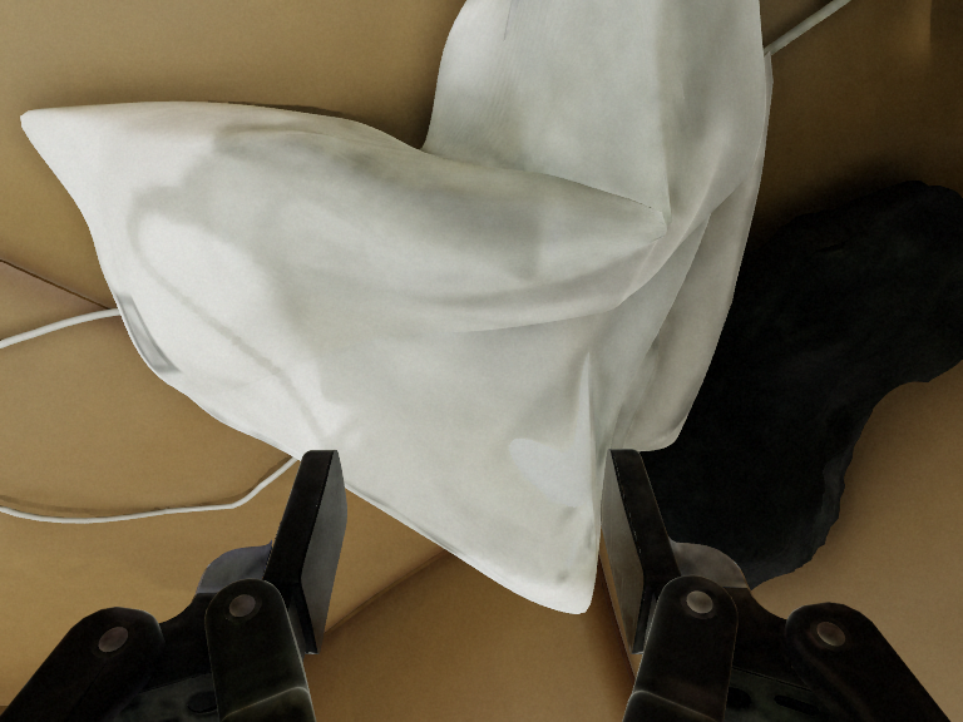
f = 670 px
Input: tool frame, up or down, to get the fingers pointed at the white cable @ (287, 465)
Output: down
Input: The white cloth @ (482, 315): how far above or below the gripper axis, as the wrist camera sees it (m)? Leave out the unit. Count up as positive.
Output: 0.017
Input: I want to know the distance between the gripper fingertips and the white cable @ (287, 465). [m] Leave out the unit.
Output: 0.295
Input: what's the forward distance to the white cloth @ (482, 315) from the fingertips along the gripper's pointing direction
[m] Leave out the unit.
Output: 0.044
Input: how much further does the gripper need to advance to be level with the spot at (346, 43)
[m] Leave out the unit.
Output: 0.121
